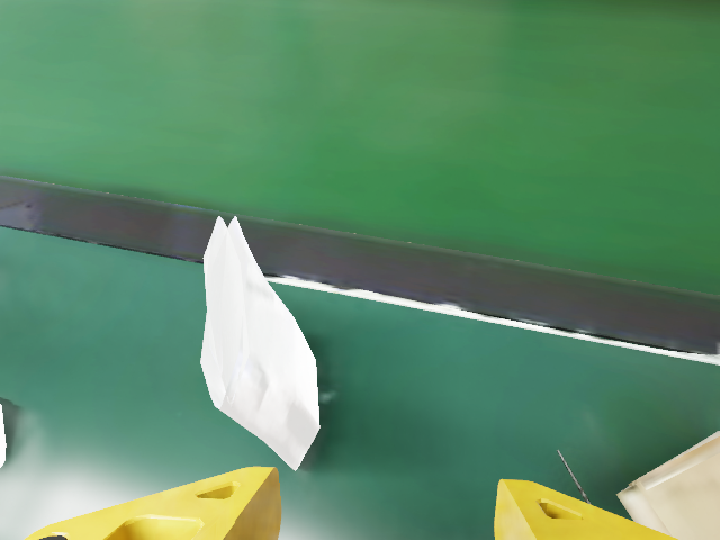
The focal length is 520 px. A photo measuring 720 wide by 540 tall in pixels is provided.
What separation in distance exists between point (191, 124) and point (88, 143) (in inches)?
2.81

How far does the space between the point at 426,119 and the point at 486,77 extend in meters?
0.053

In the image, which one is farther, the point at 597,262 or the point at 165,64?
the point at 165,64

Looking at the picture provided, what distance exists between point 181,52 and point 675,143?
33.9cm

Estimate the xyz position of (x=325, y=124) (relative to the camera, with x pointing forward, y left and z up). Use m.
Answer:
(0.332, 0.022, 0.094)

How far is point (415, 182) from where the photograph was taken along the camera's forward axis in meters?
0.300

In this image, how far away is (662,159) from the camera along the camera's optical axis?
11.37 inches

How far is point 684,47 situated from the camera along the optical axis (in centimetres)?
33.1

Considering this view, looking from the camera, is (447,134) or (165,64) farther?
(165,64)

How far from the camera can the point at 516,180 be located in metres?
0.292

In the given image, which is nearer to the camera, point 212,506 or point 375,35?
point 212,506

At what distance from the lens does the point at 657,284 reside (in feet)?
0.824

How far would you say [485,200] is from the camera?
28.8 cm

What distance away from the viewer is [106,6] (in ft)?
1.416

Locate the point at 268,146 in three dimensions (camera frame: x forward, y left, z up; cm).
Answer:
(32.8, 5.8, 7.8)

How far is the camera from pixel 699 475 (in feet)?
0.524

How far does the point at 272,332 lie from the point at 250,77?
0.800 feet
